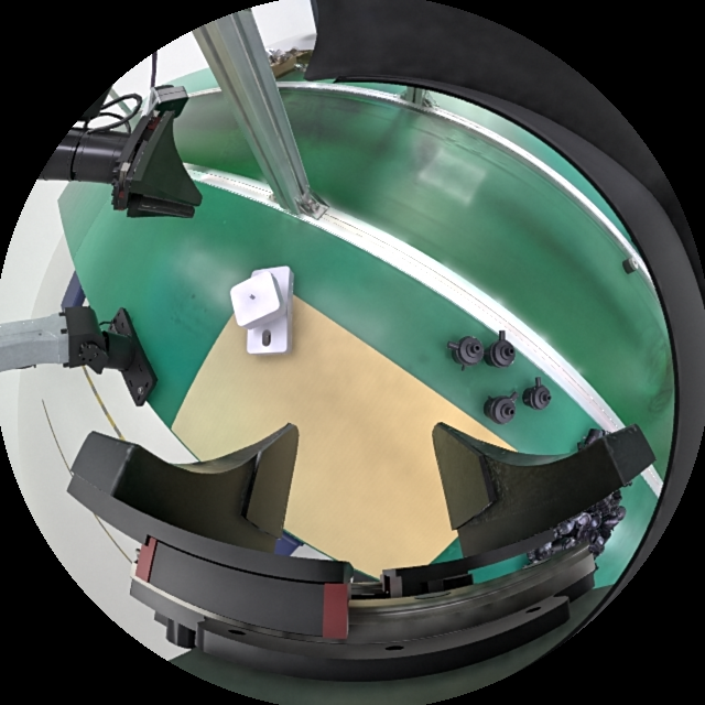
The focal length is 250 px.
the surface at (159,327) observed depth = 33.5 cm.
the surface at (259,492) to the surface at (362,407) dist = 22.0 cm.
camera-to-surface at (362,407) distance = 29.4 cm.
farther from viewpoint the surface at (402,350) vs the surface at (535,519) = The surface at (402,350).
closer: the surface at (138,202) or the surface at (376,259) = The surface at (138,202).
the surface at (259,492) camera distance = 8.0 cm.
